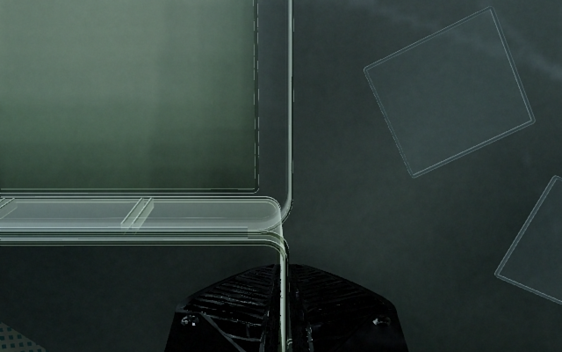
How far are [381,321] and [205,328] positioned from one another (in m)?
0.045

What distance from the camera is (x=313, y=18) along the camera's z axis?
0.686 ft

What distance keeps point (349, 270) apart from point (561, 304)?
9.2 centimetres

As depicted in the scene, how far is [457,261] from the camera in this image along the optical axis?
0.237 meters

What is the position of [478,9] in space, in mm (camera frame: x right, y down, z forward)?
(72, -61, 208)

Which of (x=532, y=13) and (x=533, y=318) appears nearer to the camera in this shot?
(x=532, y=13)

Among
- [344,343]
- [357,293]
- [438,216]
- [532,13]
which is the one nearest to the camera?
[344,343]

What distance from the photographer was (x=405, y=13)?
209 millimetres

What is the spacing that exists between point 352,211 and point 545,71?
0.295ft

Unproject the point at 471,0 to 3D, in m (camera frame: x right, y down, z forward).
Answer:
(0.069, -0.063, 0.207)

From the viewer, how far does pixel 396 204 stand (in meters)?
0.230

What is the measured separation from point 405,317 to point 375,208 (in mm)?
52

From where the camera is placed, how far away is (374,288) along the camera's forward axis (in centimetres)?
24.1

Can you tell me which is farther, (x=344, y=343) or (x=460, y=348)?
(x=460, y=348)

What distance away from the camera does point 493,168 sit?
226mm

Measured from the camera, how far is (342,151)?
8.81 inches

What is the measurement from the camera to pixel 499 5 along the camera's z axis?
0.208 meters
